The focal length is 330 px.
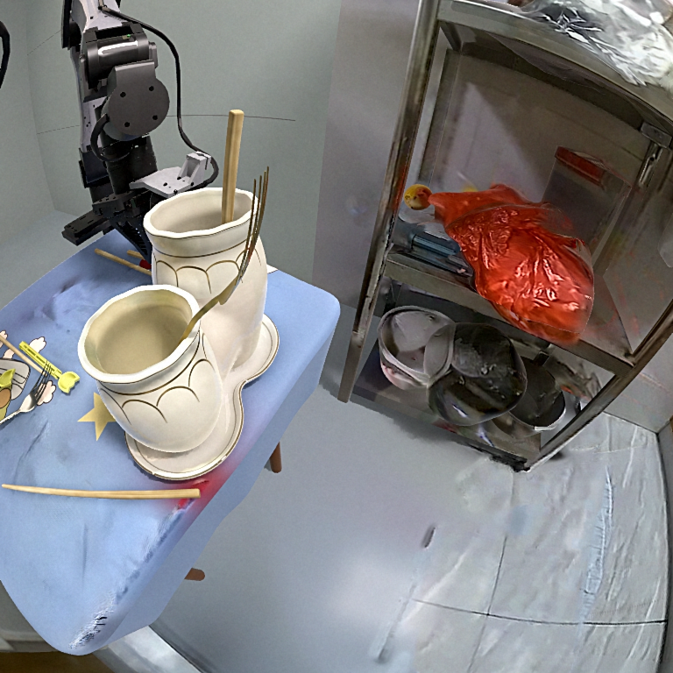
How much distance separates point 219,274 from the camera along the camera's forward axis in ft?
0.682

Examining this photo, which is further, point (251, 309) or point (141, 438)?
point (251, 309)

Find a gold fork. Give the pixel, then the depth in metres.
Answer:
(191, 324), 0.162 metres

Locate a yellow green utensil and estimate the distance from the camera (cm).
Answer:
(64, 384), 25.9 cm

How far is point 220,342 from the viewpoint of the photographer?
0.731 feet

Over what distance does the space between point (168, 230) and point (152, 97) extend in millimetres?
126

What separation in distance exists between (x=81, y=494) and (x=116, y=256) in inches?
13.94

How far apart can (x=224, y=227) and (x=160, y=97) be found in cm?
16.2

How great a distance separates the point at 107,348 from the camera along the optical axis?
0.621 feet

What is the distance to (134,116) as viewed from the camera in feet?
0.641

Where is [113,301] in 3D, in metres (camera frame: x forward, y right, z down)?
(0.185, -0.150, -0.023)

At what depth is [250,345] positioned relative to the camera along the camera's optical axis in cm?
28.3

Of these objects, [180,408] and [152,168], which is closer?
[180,408]

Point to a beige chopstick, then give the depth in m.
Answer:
(238, 115), 0.137 m

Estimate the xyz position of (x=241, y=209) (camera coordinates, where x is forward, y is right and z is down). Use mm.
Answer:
(239, -75, -100)

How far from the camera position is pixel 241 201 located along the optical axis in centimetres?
23.6

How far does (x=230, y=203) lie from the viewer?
0.181 metres

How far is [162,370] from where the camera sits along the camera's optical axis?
155 mm

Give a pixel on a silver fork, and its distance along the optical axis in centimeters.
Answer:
(31,401), 23.7 centimeters

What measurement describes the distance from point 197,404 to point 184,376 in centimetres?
2.5
